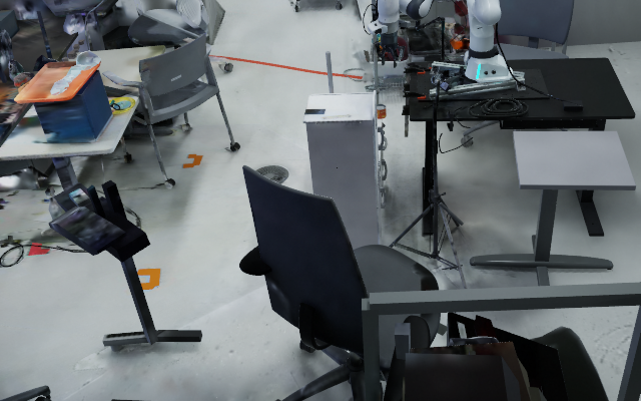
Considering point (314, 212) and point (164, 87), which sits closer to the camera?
point (314, 212)

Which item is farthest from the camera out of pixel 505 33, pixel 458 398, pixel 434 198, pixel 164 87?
pixel 505 33

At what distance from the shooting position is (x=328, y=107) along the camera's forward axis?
3.263m

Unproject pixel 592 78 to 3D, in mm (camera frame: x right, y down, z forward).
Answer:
(1320, -591, 3558)

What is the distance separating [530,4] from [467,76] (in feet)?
3.412

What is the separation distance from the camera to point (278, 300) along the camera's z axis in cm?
263.9

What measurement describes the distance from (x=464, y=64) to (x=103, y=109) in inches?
73.48

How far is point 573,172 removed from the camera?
3029mm

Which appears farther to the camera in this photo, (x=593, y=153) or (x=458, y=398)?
(x=593, y=153)

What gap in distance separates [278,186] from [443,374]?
75.3cm

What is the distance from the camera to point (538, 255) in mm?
3466

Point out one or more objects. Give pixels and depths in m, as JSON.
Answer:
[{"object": "grey chair", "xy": [305, 265], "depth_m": 2.399}, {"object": "grey cabinet", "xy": [379, 232], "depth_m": 3.487}]

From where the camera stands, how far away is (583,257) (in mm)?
3496

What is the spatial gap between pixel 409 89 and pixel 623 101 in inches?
40.32

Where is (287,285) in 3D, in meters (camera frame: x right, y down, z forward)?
(-0.113, 0.293, 2.535)

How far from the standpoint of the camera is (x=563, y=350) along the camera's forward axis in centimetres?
286.3

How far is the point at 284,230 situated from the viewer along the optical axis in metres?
2.367

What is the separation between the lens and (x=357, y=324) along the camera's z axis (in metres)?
2.436
